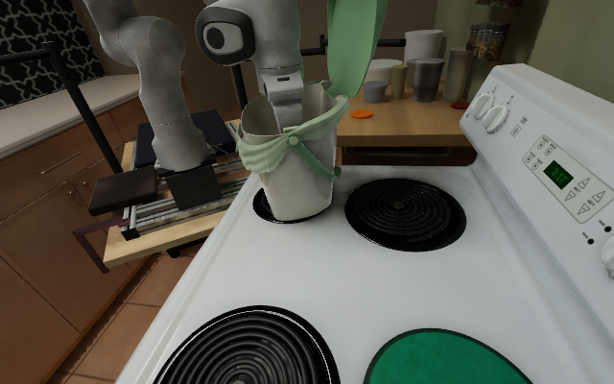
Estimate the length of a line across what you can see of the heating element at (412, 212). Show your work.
Real size ≈ 19.6 cm
Opposite edges: (357, 194), (447, 225)
Size in the image = √((447 - 357)² + (225 - 194)²) = 95 px
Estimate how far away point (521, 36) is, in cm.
74.2
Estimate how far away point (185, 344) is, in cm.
39.9
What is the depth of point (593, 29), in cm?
50.7
